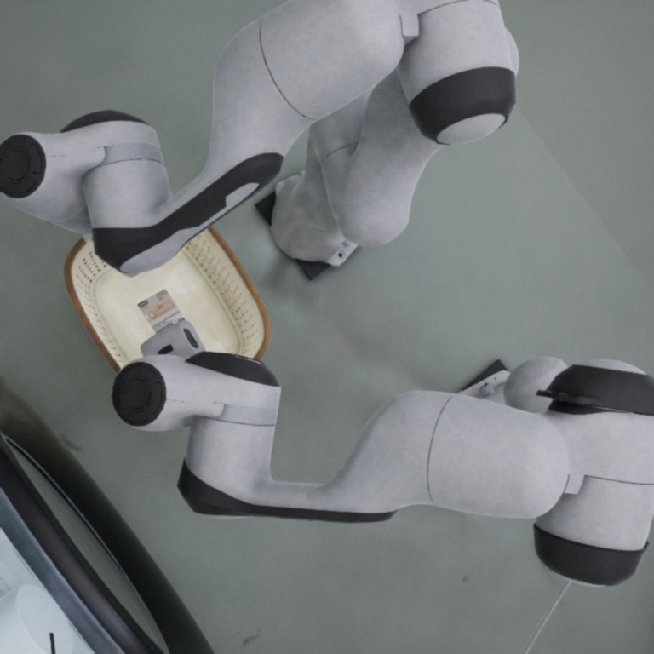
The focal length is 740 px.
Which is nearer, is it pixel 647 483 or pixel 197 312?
pixel 647 483

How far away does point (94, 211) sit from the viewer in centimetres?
82.9

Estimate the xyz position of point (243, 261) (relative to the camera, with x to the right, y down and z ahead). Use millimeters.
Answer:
(-150, -118, 1332)

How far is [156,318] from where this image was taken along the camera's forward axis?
1.214 metres

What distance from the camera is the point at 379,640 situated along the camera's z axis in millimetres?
1283

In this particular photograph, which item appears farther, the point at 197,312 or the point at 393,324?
the point at 393,324

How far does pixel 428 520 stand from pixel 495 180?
67.0 cm

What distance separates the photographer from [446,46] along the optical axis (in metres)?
0.676

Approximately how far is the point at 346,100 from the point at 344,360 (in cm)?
69.7

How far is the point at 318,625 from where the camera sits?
1.263 metres

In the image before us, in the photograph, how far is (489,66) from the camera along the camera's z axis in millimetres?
677

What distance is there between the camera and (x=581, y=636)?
4.493ft

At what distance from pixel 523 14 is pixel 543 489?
1.225m

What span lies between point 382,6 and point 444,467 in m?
0.413

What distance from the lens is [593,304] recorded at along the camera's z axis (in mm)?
1485

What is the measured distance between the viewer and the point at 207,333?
48.46 inches

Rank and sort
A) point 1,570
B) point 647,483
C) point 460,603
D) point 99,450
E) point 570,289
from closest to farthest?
point 1,570 → point 647,483 → point 99,450 → point 460,603 → point 570,289

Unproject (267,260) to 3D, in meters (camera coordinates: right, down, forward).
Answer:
(-0.107, -0.121, 1.342)

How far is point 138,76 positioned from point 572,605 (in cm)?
125.1

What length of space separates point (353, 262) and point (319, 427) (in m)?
0.311

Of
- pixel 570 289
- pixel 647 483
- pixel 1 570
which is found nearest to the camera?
pixel 1 570

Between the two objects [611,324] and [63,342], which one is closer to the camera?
[63,342]

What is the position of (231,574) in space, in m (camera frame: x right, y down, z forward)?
(-0.160, 0.413, 1.243)
